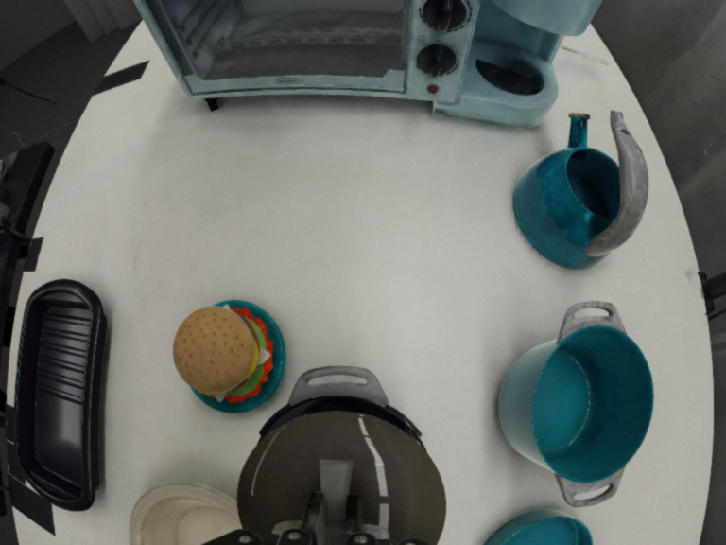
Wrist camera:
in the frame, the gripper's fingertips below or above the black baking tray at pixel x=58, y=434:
below
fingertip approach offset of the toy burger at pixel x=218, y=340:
3 inches
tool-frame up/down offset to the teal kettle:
up by 8 inches
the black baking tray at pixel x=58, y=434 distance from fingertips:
14 inches
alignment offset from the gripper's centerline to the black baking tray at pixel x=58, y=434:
left by 13 inches, down by 2 inches
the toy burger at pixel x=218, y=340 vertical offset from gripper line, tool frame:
up by 3 inches
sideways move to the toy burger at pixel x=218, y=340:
left by 3 inches
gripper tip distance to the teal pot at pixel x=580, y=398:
10 inches
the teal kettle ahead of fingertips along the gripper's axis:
6 inches
